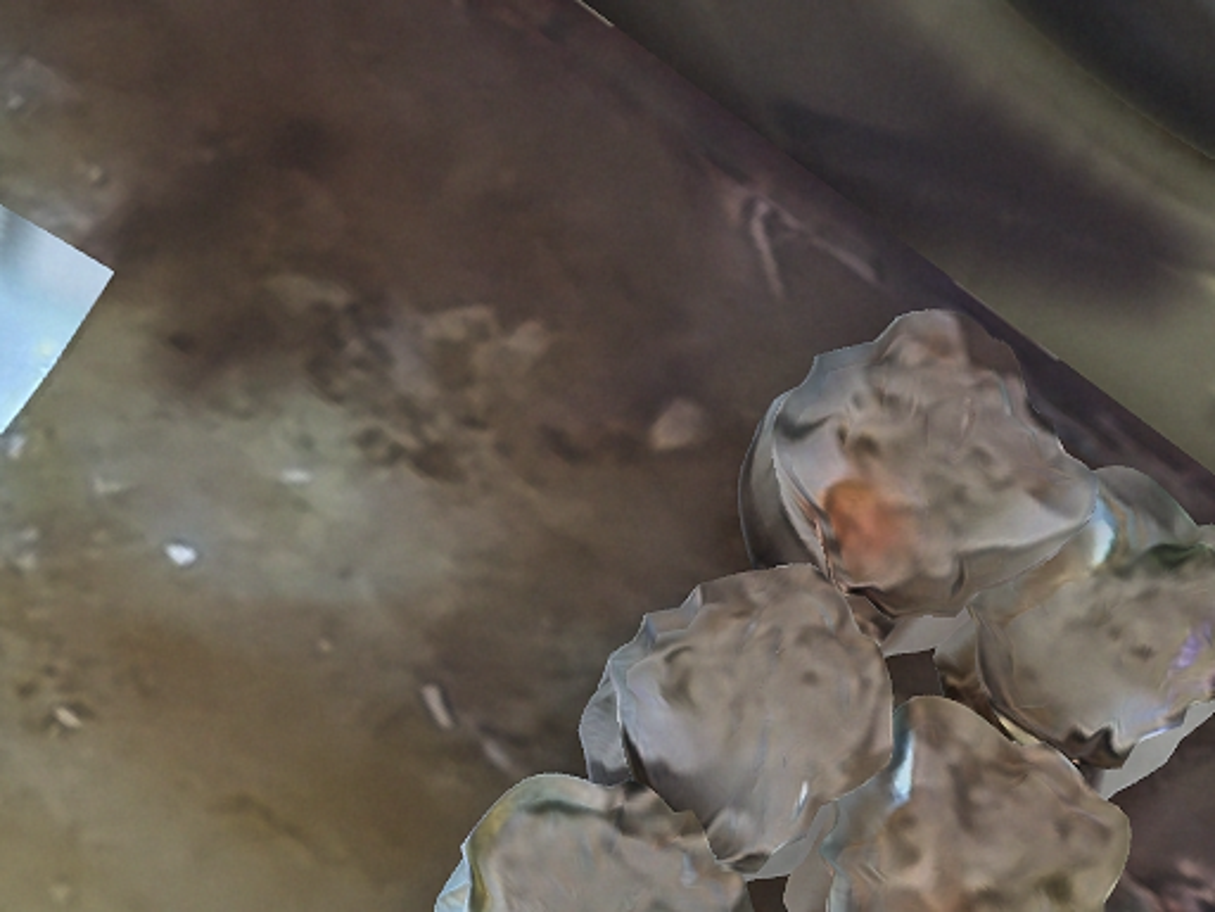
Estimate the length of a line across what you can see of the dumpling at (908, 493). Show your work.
Actual size: about 3.4 cm
Endpoints: (811, 368), (985, 591)
Size in the image = sqrt((985 - 811)^2 + (591 - 368)^2) = 283 px
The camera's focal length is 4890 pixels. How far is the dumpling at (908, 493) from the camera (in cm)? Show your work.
Distance = focal length * actual size / size in the image = 4890 * 3.4 / 283 = 58.7 cm
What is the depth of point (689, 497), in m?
0.598
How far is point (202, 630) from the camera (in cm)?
58.1
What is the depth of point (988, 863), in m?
0.562
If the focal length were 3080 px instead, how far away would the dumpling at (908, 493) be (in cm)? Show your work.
Distance = focal length * actual size / size in the image = 3080 * 3.4 / 283 = 37.0 cm
